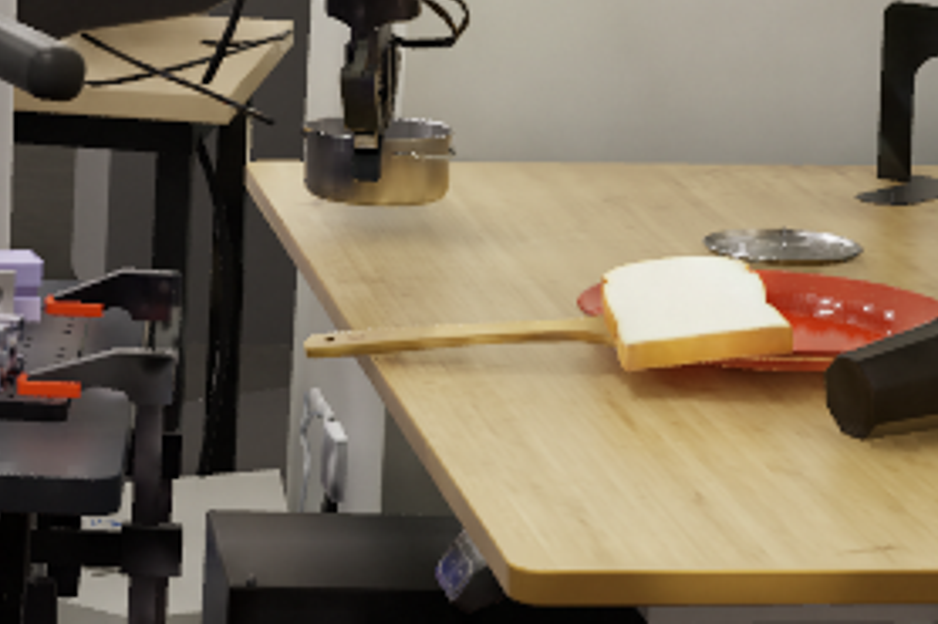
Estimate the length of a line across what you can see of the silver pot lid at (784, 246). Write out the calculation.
Physical size ≈ 12.3 cm
Endpoints: (709, 246), (863, 246)
Apparent size = 863 - 709 = 154 px
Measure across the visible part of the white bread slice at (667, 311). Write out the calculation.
Physical size ≈ 10.5 cm
Endpoints: (604, 319), (769, 300)
Apparent size = √((769 - 604)² + (319 - 300)²) = 166 px
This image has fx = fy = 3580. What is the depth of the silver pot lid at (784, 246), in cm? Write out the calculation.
Distance = focal length × physical size / apparent size = 3580 × 12.3 / 154 = 285.9 cm
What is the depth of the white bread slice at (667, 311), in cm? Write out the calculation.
Distance = focal length × physical size / apparent size = 3580 × 10.5 / 166 = 226.4 cm
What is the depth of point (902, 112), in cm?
303.0
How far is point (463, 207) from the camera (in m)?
2.89
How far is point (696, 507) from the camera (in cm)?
200.7
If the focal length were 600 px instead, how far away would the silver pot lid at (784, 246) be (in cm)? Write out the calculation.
Distance = focal length × physical size / apparent size = 600 × 12.3 / 154 = 47.9 cm
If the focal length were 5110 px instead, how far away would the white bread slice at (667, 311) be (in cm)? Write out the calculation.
Distance = focal length × physical size / apparent size = 5110 × 10.5 / 166 = 323.2 cm
